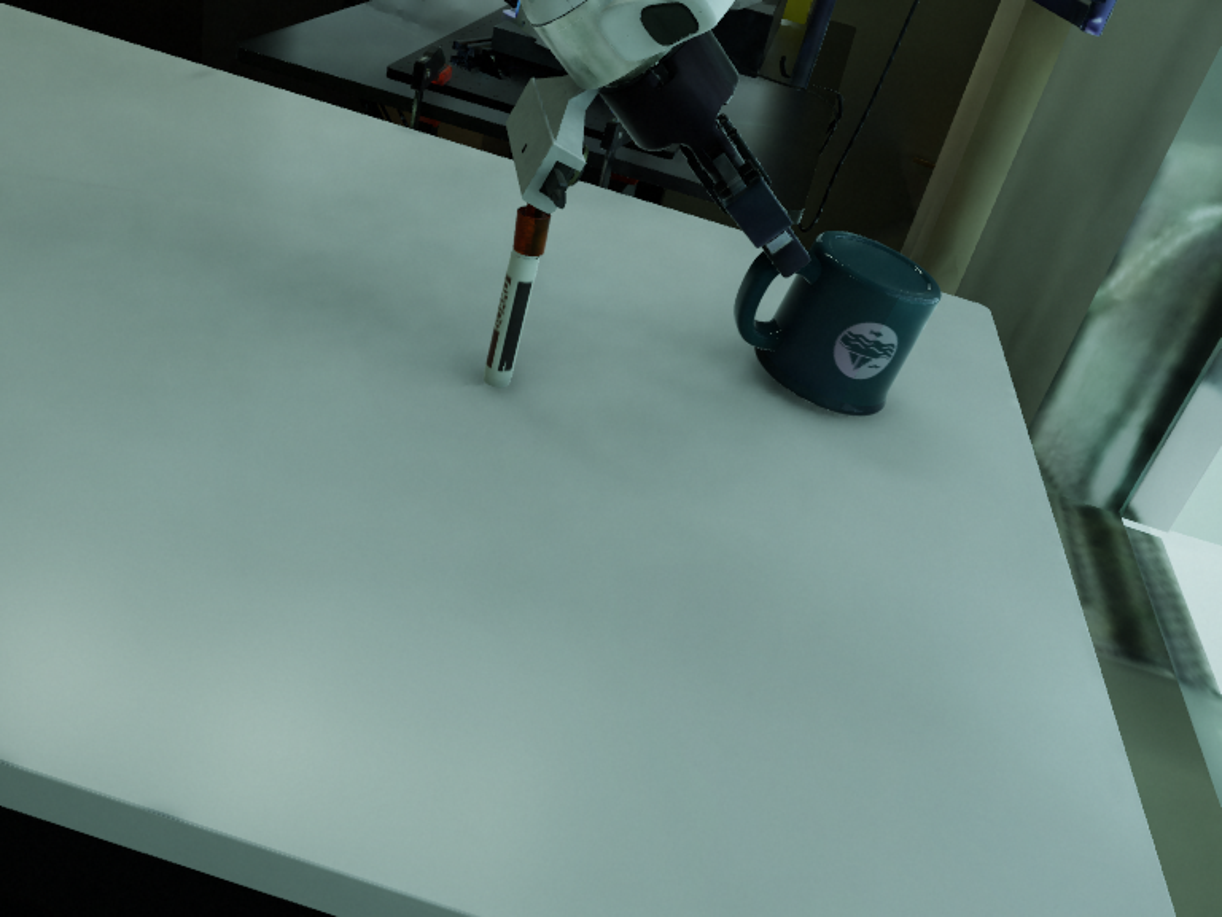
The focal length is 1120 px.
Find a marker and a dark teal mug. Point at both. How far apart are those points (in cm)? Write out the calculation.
Marker: at (498, 354), depth ≈ 69.1 cm
Dark teal mug: at (813, 344), depth ≈ 76.3 cm
Offset across the image ≈ 20.7 cm
Depth offset = 76.3 - 69.1 = 7.2 cm
Total distance = √(offset across the image² + depth offset²) = √(20.7² + 7.2²) = 21.9 cm
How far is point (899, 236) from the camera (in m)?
2.504
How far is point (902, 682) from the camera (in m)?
0.557
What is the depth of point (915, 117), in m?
2.375
